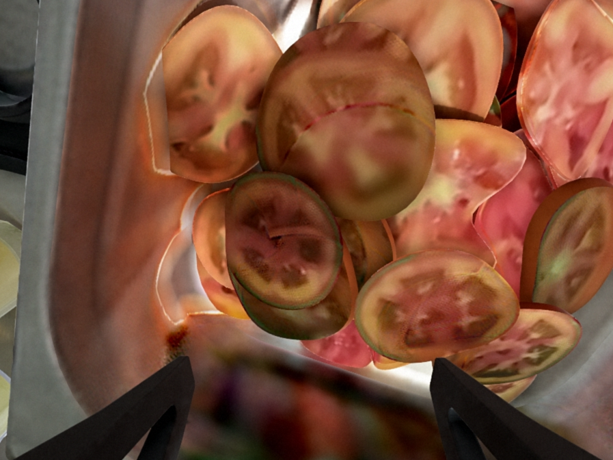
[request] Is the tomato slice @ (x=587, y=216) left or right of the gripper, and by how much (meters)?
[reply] Approximately 0.13 m right.
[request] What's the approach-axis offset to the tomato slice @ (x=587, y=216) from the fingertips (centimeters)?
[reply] Still 7 cm.
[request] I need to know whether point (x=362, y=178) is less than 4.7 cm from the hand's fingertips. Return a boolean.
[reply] false
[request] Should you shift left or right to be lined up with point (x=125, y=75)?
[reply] Confirmed: left.
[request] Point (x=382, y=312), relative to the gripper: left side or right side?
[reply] The answer is right.
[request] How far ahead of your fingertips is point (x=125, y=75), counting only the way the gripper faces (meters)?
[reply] Something like 0.03 m.
